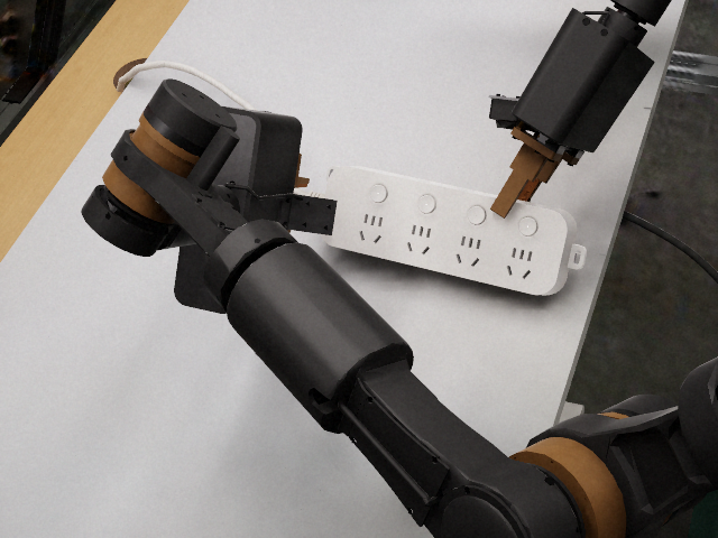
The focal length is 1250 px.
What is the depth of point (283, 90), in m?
1.206
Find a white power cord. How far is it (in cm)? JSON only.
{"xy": [185, 67], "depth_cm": 119.3}
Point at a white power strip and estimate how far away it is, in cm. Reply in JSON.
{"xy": [549, 248], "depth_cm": 95.5}
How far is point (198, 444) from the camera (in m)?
0.933
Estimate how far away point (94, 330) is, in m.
1.023
